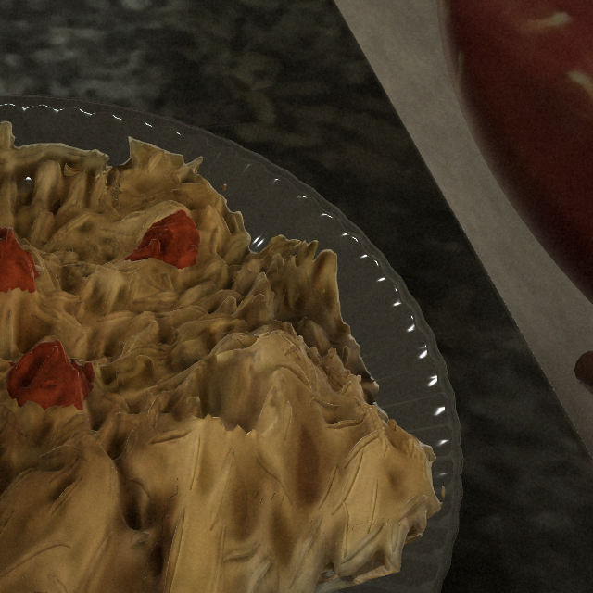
Q1. Which is nearer in depth, the point at (579, 129) or the point at (305, 465)? Answer in a sentence.
A1. Pretty sure it's the point at (305, 465).

Q2. How far does the camera sit from the point at (382, 203) in m? Roughly is fine. Tell me briefly.
A2. 0.40 meters or so.

Q3. What's farther from the viewpoint: the point at (577, 250) or the point at (207, 92)? Tell me briefly.
A3. the point at (577, 250)

Q4. Looking at this photo, what's the depth of the point at (399, 177) in m? Roughly is fine. Tell me briefly.
A4. 0.41 meters or so.

Q5. how far apart the point at (577, 250) and the point at (399, 177)
I need it in m. Roughly is fine. Tell me briefly.
A5. Looks like 0.36 meters.

